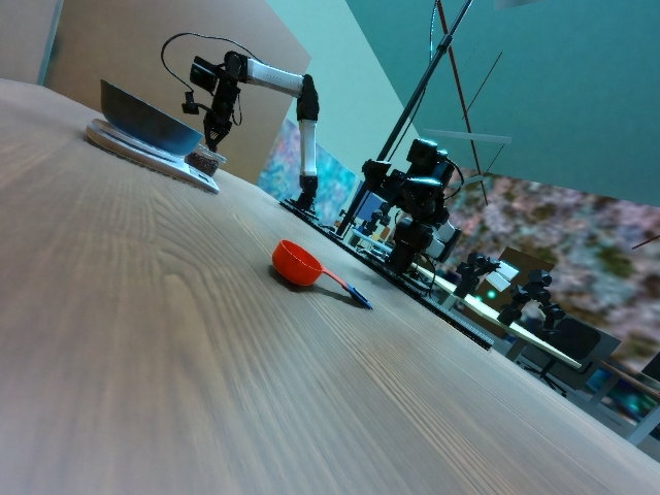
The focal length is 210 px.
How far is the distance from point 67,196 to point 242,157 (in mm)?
1135

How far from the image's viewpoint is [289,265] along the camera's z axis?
23.2cm

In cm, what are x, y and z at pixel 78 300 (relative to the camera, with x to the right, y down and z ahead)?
(-12.5, 2.6, 10.5)

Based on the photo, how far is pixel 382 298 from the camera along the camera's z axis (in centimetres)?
38.1

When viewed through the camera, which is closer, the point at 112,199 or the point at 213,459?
the point at 213,459

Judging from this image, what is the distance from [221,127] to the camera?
0.680 metres

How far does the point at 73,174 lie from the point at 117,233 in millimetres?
137

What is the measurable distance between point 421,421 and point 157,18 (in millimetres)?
1376

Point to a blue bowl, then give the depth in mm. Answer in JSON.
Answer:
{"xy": [163, 127], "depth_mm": 395}

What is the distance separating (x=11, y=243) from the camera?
0.116 meters

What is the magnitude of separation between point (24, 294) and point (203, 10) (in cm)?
129.5

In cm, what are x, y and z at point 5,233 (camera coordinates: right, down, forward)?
(-18.3, -0.8, 12.0)

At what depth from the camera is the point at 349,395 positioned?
5.33 inches

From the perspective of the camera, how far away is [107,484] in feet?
0.200

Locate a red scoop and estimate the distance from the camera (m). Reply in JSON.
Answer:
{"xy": [296, 261], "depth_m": 0.230}

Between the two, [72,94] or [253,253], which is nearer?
[253,253]

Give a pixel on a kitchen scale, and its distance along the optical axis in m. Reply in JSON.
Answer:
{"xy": [98, 133], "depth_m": 0.365}

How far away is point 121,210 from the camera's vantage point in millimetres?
208

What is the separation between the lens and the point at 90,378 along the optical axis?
0.263ft

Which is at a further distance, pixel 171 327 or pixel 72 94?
pixel 72 94
